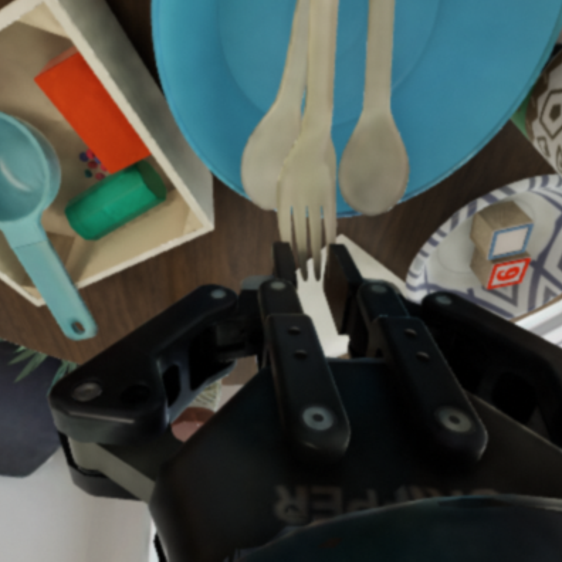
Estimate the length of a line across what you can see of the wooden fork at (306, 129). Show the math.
True size ~ 9.5 cm
Edge pixels: (305, 280), (308, 14)
Size in the image = sqrt((308 - 305)**2 + (280 - 14)**2) = 266 px
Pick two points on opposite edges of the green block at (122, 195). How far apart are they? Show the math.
True size ~ 6.5 cm
Edge pixels: (71, 226), (158, 175)
Size in the image = sqrt((158 - 71)**2 + (226 - 175)**2) = 101 px
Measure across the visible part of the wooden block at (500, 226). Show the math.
True size ~ 4.1 cm
Edge pixels: (495, 204), (508, 255)
Size in the image = sqrt((508 - 495)**2 + (255 - 204)**2) = 53 px
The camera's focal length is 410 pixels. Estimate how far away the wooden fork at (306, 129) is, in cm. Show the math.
Depth = focal length * true size / size in the image = 410 * 9.5 / 266 = 14.6 cm
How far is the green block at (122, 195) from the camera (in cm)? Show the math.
Depth = focal length * true size / size in the image = 410 * 6.5 / 101 = 26.4 cm
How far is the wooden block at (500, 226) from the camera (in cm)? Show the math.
Depth = focal length * true size / size in the image = 410 * 4.1 / 53 = 31.7 cm
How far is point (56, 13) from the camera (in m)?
0.158
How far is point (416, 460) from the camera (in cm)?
7.4
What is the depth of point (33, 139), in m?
0.214
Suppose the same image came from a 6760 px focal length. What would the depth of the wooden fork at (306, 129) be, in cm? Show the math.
Depth = focal length * true size / size in the image = 6760 * 9.5 / 266 = 241.4 cm
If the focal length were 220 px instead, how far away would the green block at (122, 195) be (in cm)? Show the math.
Depth = focal length * true size / size in the image = 220 * 6.5 / 101 = 14.2 cm
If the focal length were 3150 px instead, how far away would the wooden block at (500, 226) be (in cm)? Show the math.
Depth = focal length * true size / size in the image = 3150 * 4.1 / 53 = 243.7 cm
